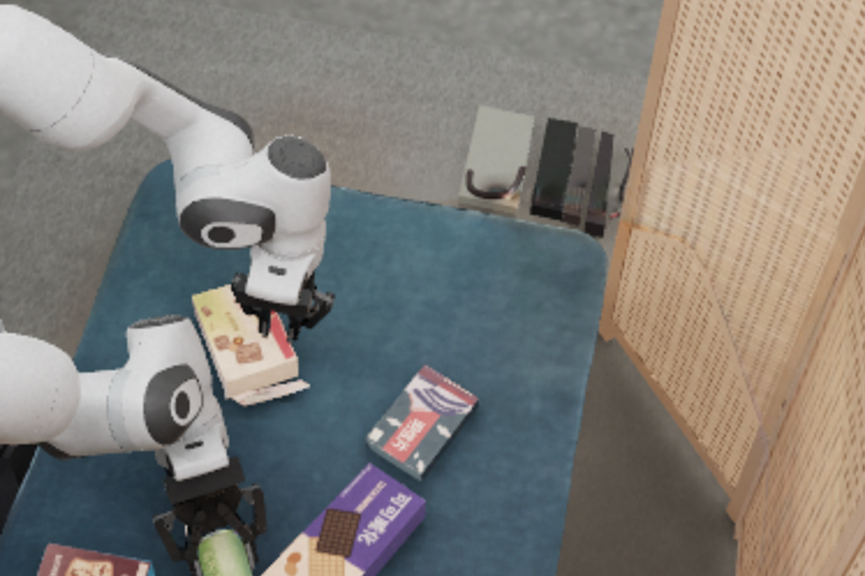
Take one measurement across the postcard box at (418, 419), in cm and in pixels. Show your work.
True size ≈ 9.7 cm
Edge pixels: (395, 402), (450, 444)
Size in pixels = sqrt((450 - 395)^2 + (444 - 402)^2) = 69 px
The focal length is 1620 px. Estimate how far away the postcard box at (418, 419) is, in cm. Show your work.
Distance from the camera = focal length * true size / size in pixels = 1620 * 9.7 / 69 = 227.7 cm
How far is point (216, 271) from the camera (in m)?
2.36
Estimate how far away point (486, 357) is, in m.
2.33
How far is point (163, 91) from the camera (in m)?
1.88
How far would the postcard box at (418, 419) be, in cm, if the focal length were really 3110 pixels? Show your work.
Distance from the camera = focal length * true size / size in pixels = 3110 * 9.7 / 69 = 437.2 cm
